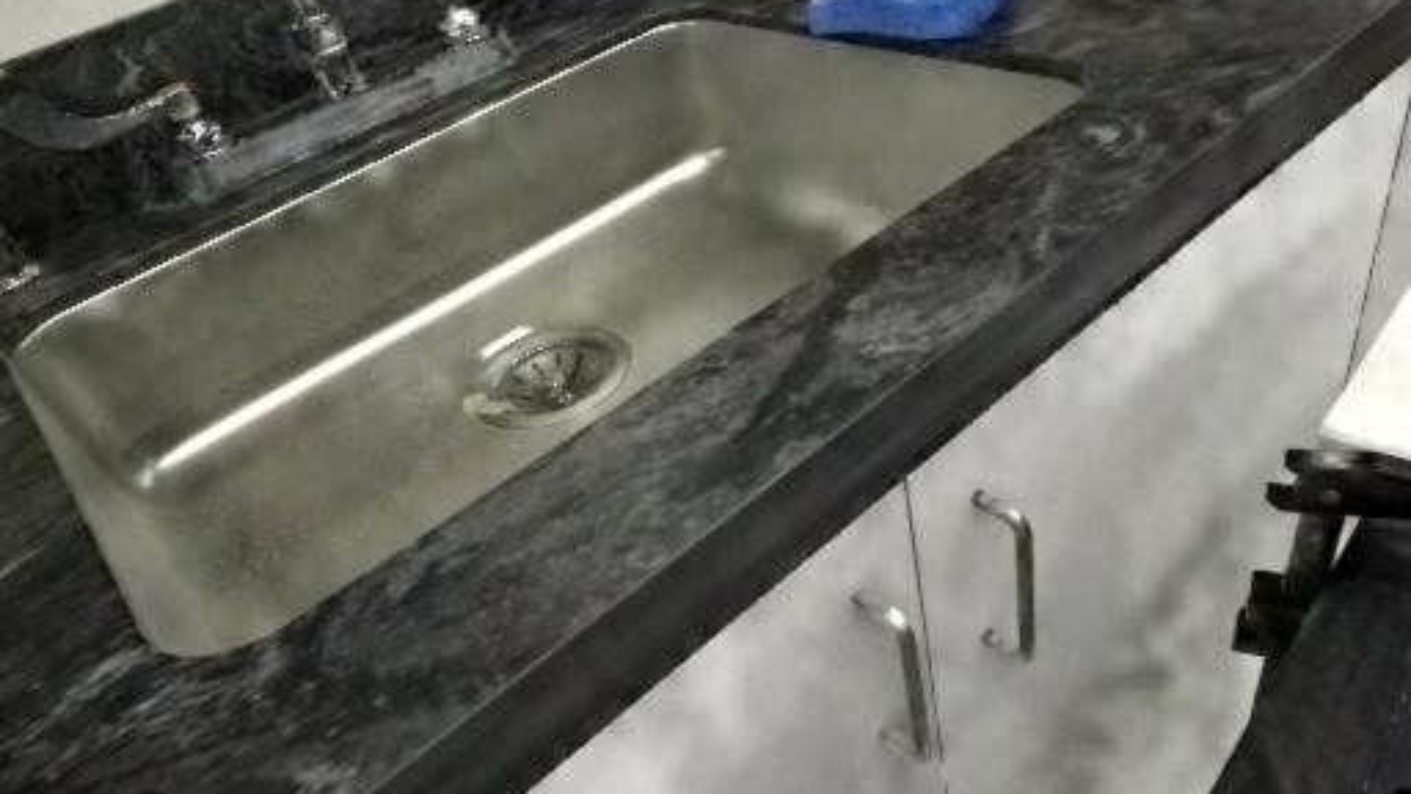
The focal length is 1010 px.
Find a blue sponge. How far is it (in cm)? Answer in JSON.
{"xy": [874, 6], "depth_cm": 64.5}
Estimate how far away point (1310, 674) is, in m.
0.39
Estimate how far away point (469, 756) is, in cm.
30.5
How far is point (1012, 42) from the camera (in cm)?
60.2
